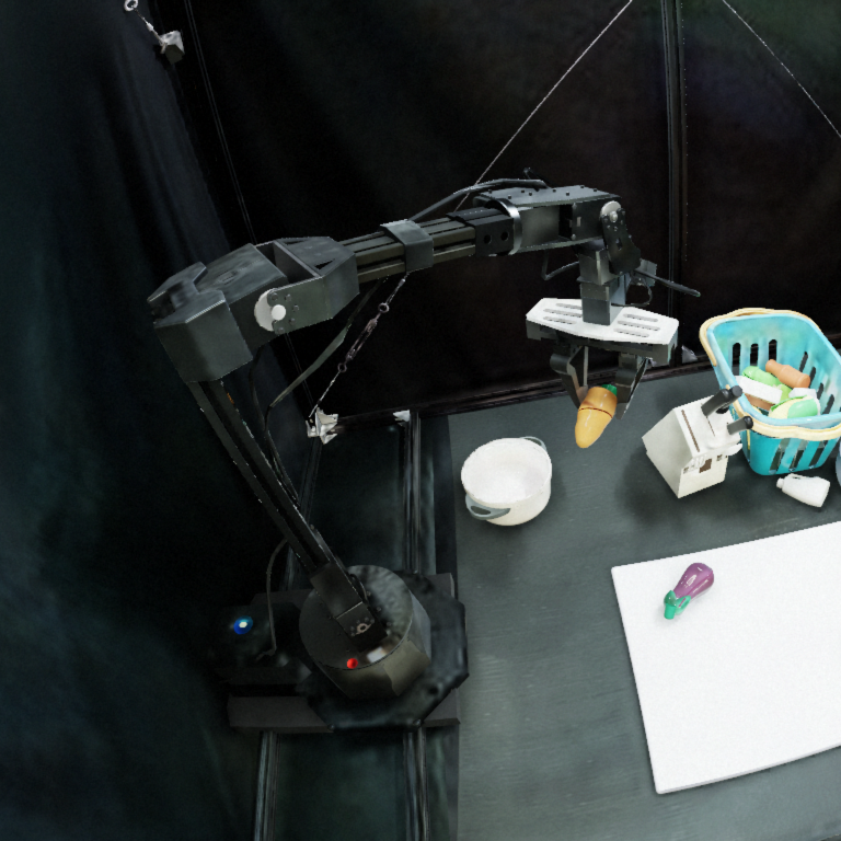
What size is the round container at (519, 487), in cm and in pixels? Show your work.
Physical span ≈ 11.7 cm
Edges: (465, 489), (551, 473)
Apparent span = √((551 - 465)² + (489 - 473)²) = 87 px
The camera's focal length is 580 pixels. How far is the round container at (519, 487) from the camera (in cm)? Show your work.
Distance from the camera = focal length · physical span / apparent span = 580 · 11.7 / 87 = 78.0 cm
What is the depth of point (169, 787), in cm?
36.8
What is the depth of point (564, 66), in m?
0.63
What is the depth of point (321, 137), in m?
0.66
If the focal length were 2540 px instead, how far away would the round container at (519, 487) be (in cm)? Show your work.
Distance from the camera = focal length · physical span / apparent span = 2540 · 11.7 / 87 = 341.6 cm
